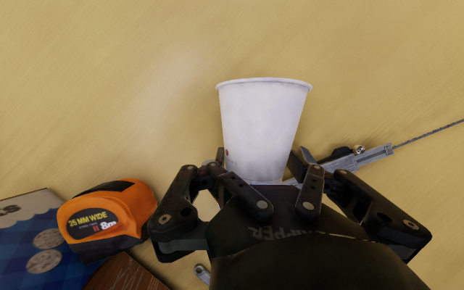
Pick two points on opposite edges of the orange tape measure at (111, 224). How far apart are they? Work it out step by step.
Physical size ≈ 7.9 cm
Endpoints: (95, 186), (123, 251)
Apparent size = sqrt((123 - 95)^2 + (251 - 186)^2) = 71 px
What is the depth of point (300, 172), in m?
0.134
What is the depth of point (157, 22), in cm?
17.1
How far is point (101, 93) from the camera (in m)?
0.178
